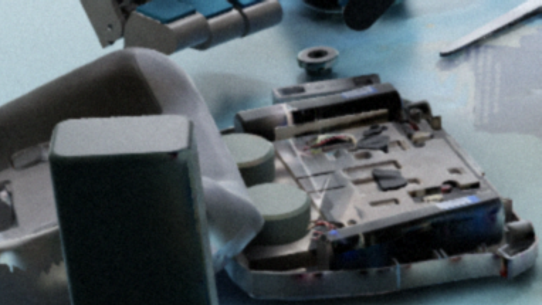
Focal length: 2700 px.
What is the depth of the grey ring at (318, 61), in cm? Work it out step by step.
True size ≈ 2.0 cm
Edges: (296, 61), (339, 61)
Size in pixels = 339 − 296 = 43 px
Distance from the camera = focal length × true size / size in pixels = 2700 × 2.0 / 43 = 125.6 cm
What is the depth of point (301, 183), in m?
1.110
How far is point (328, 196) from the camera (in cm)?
109.8
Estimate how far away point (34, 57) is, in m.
1.317
